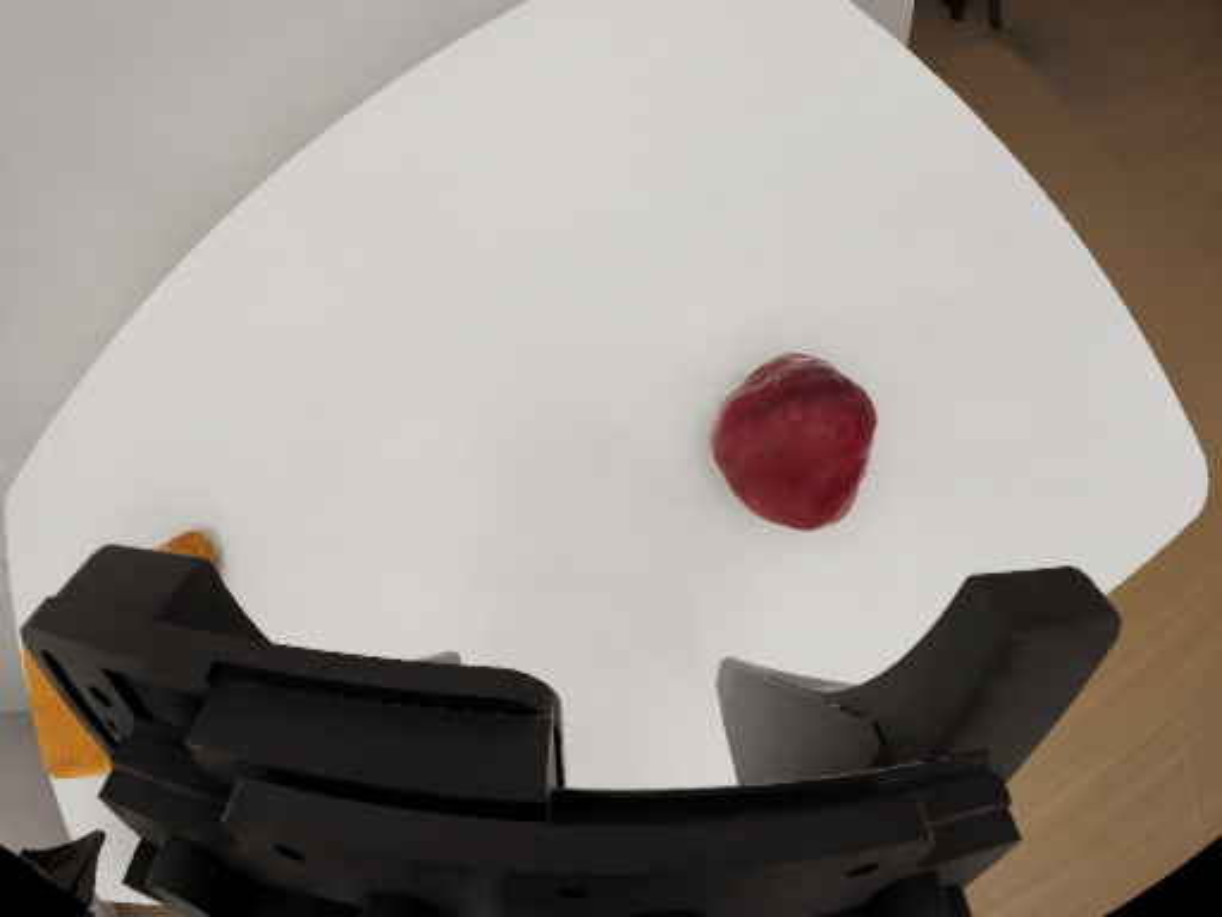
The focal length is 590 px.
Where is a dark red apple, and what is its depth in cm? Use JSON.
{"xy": [800, 464], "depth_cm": 22.7}
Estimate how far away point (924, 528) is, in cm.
26.6
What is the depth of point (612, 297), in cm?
33.1
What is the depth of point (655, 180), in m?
0.338
